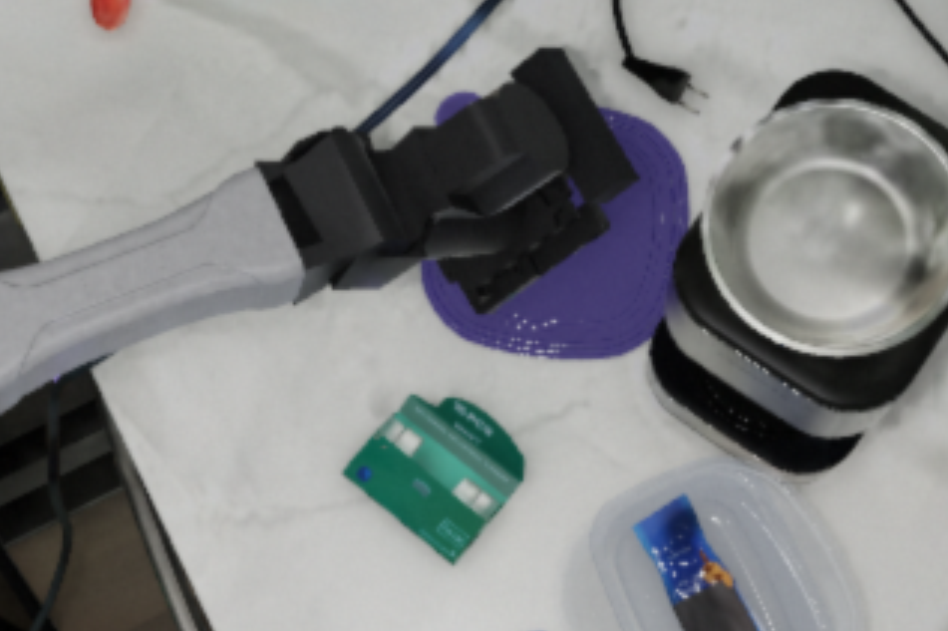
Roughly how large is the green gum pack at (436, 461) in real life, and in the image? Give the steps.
Physical size ≈ 9.1 cm
Opposite edges: (386, 420), (496, 511)
Size in the image = √((496 − 386)² + (511 − 420)²) = 143 px
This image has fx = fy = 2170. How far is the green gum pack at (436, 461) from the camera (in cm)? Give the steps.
Depth = focal length × physical size / size in the image = 2170 × 9.1 / 143 = 138.1 cm
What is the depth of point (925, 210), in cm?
114.3
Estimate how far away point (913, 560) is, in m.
1.360
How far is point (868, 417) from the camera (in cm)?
115.8
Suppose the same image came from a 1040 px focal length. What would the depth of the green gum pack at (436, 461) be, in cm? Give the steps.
Depth = focal length × physical size / size in the image = 1040 × 9.1 / 143 = 66.2 cm
